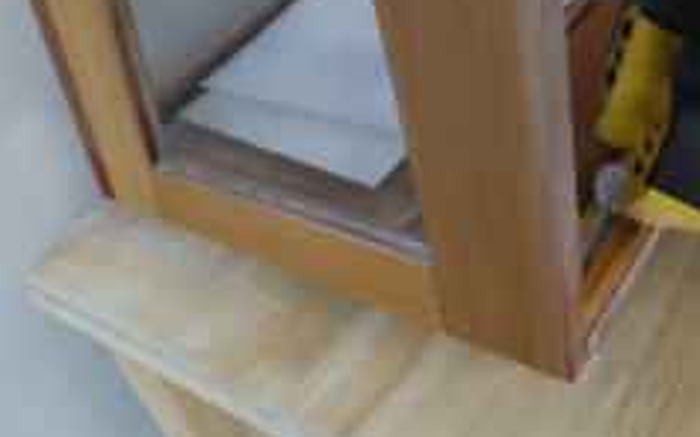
What's the depth of the surface at (270, 320) in this frame? Report lengths in millimetres. Reply in plain English.
Around 385mm.
How far back from the lens is the surface at (654, 137)? Report lengths in millimetres. Reply in plain English.
The camera is 292mm from the surface at (654, 137).
In this photo, does the surface at (609, 385) lie less than 200mm from the point the shot was taken from? Answer yes or no.
no
